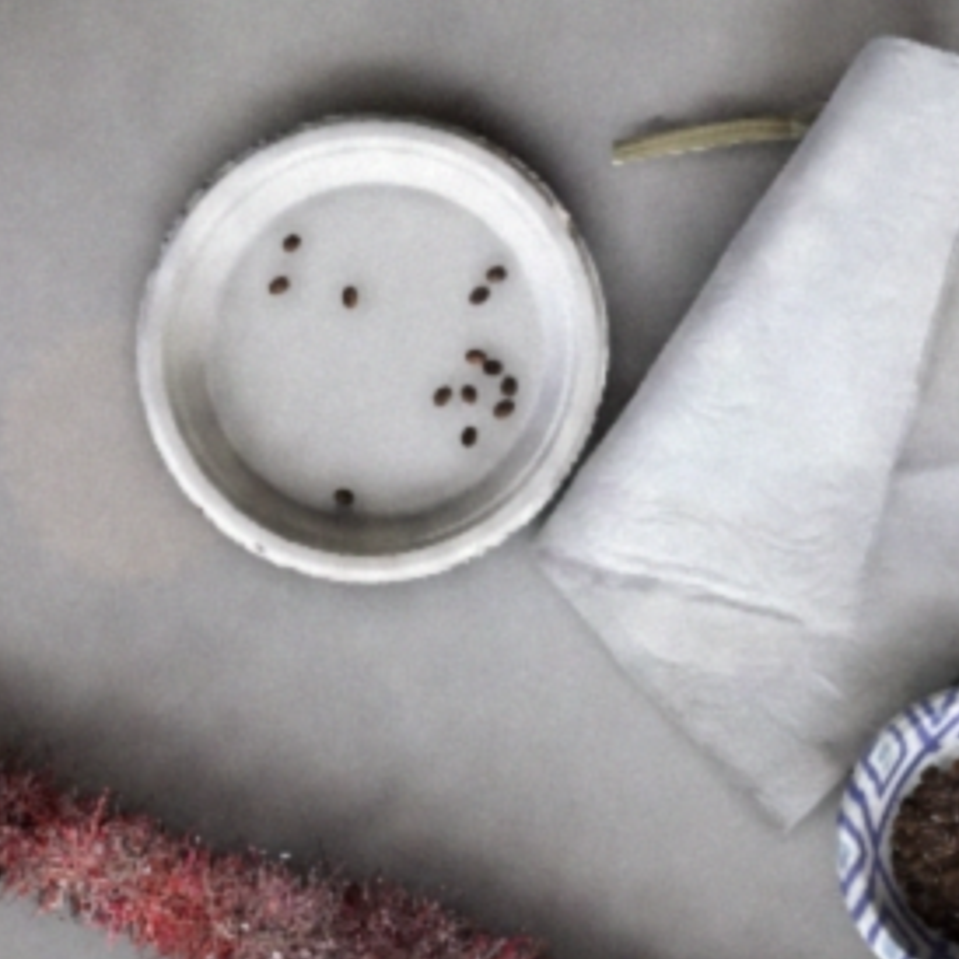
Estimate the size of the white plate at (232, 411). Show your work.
Real size ≈ 22.3 cm
Edges: (205, 514), (538, 180)
Apparent size = sqrt((538 - 205)^2 + (514 - 180)^2) = 472 px
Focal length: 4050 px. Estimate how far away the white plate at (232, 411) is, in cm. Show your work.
Distance from the camera = focal length * real size / apparent size = 4050 * 22.3 / 472 = 191.3 cm
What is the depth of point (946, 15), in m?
1.938
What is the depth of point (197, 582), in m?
1.937
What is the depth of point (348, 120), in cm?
192.4
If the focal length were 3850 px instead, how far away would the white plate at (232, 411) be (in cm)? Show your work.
Distance from the camera = focal length * real size / apparent size = 3850 * 22.3 / 472 = 181.9 cm
